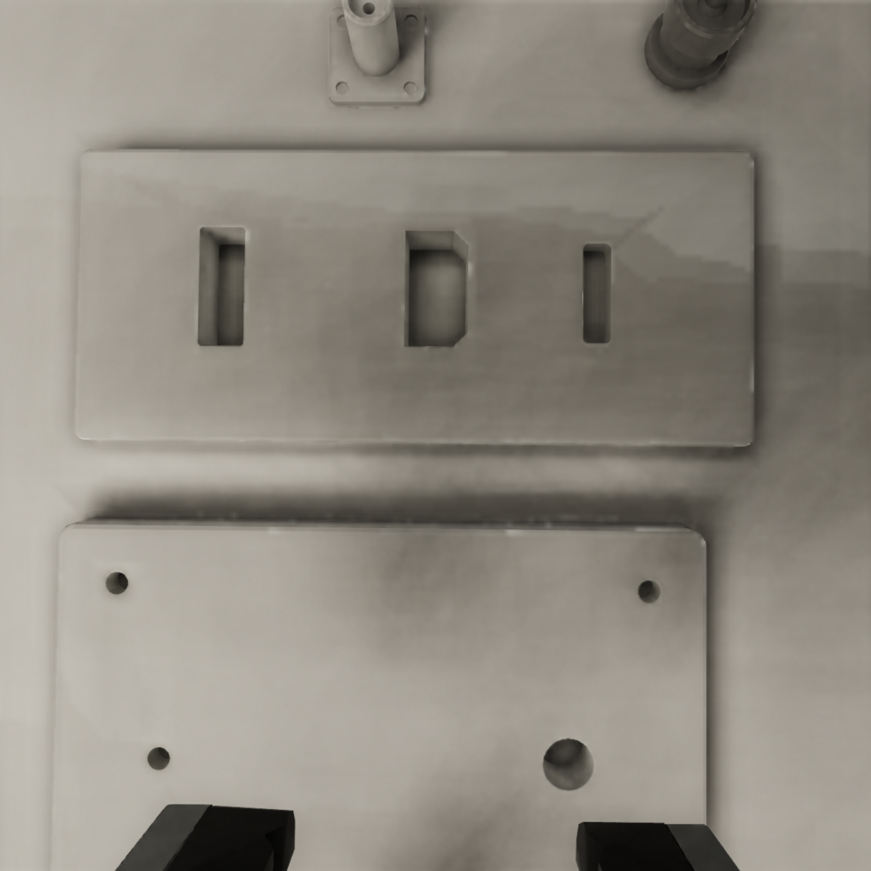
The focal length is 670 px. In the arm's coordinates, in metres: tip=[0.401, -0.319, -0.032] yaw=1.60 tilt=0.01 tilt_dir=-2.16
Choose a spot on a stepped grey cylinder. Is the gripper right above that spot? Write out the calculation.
Stepped grey cylinder: at (675, 52)
Spot straight below the gripper: (437, 753)
Error right in the image ~ 0.038 m
Error up in the image ~ 0.121 m
Image right, in the arm's axes = (cos(yaw), sin(yaw)) = (cos(1.60), sin(1.60)) = (-0.029, 1.000)
Image up, in the arm's axes = (-sin(yaw), cos(yaw)) = (-1.000, -0.029)
Move = error right * image right + error up * image up = 0.038 * (-0.029, 1.000) + 0.121 * (-1.000, -0.029) = (-0.122, 0.034) m
New position = tip + move = (0.401, -0.319) + (-0.122, 0.034) = (0.279, -0.285) m
Distance to move = sqrt((-0.122)**2 + 0.034**2) = 0.127 m
Lined up (within 0.02 m)? 0.127 >= 0.02, so no
